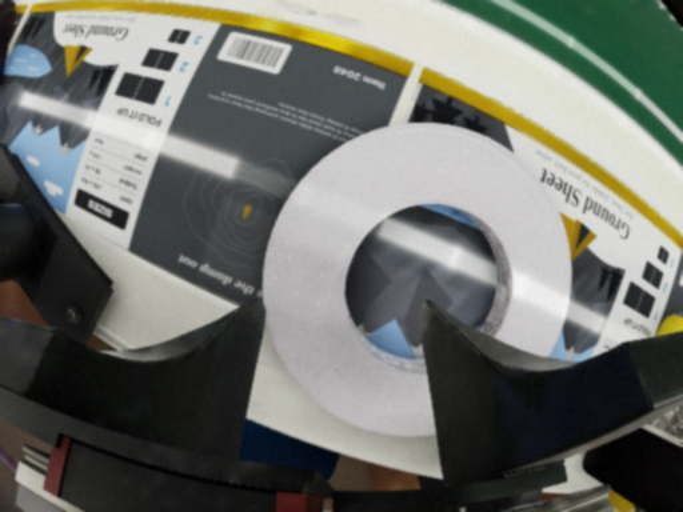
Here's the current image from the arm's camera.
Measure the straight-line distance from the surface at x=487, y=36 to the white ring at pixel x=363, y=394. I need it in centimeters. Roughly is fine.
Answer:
My estimate is 26 cm.
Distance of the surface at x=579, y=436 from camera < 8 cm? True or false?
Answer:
true
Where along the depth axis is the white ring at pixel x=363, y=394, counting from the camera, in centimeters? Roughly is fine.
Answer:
About 20 cm from the camera.
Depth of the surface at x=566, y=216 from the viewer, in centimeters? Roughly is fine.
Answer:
It's roughly 21 cm from the lens.
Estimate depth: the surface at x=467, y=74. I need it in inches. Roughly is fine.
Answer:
I'd estimate 8 in.
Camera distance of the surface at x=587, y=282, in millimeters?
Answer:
I'd say 210 mm.
